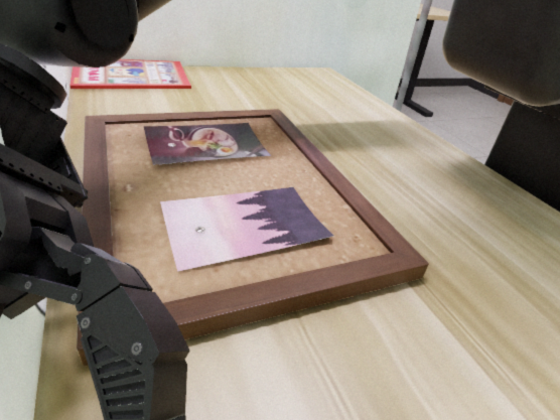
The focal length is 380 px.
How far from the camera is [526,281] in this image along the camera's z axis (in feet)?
1.227

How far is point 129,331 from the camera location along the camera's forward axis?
6.13 inches

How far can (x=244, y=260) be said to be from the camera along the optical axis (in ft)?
1.113

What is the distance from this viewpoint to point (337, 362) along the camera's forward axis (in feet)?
0.923

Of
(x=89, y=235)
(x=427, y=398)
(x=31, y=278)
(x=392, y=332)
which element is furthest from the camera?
(x=392, y=332)

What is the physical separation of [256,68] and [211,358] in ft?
2.512

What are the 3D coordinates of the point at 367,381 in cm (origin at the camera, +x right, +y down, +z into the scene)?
(6.3, 12.3, 27.1)

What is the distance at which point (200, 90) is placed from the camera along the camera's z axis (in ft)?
2.422

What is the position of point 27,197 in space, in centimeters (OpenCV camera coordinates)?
(-12.7, -0.6, 19.5)

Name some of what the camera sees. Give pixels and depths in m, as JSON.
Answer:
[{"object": "red picture book", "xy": [177, 77], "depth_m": 0.766}]

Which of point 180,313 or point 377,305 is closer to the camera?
point 180,313

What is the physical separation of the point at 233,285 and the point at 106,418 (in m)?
0.170

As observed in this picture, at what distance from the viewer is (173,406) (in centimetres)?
15.7

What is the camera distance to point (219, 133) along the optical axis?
0.542 metres

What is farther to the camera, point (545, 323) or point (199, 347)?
point (545, 323)

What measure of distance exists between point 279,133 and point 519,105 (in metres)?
0.365

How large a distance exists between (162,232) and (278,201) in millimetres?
127

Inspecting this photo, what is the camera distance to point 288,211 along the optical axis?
0.407m
